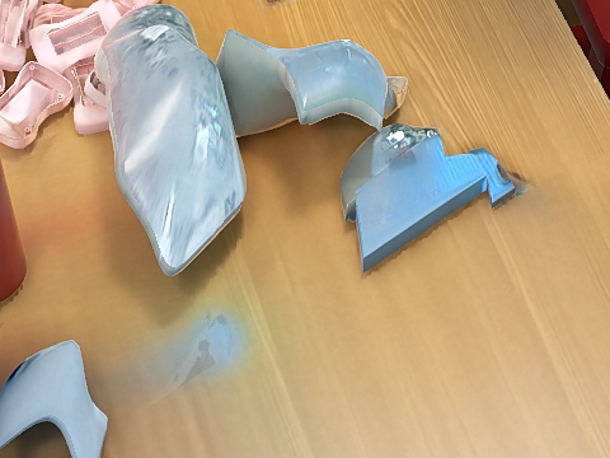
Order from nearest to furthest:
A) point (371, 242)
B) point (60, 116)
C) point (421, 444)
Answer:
point (421, 444) < point (371, 242) < point (60, 116)

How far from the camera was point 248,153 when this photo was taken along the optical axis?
158.7 centimetres

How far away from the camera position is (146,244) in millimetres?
1530

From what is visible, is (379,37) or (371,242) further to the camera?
(379,37)

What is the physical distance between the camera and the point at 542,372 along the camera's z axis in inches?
56.76

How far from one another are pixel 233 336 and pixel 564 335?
0.268 metres

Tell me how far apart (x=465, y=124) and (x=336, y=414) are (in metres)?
0.317

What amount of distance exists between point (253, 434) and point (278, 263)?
0.541 feet

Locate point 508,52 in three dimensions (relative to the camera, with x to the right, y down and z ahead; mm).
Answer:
(185, -160, 1649)

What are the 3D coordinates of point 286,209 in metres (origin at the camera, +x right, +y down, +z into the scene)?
(-0.016, -0.017, 1.548)

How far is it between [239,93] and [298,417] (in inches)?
11.71

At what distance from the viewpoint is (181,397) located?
143.8 centimetres

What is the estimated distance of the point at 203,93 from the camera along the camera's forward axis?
151.1cm

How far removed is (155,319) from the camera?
1483 mm

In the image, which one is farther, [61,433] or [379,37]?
[379,37]

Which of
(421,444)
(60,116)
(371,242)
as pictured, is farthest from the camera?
(60,116)

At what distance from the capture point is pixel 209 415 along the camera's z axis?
4.682ft

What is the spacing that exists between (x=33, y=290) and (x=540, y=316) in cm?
41.8

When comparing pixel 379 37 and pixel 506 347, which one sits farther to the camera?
pixel 379 37

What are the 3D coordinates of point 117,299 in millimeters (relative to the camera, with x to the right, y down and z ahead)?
(-155, 58, 1497)

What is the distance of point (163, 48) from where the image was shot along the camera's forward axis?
1530 mm

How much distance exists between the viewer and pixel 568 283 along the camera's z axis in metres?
1.493
